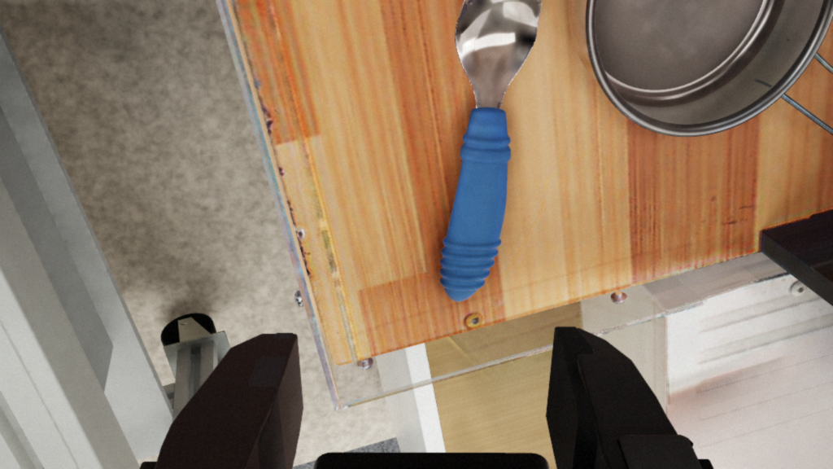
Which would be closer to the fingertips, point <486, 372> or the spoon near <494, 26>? The spoon
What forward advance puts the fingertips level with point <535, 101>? 16.2cm
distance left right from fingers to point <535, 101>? Right 4.5cm
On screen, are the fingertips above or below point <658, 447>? Above
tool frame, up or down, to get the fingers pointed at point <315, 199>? Down
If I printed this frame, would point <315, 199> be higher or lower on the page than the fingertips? Higher
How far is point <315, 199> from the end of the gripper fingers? 15.1cm
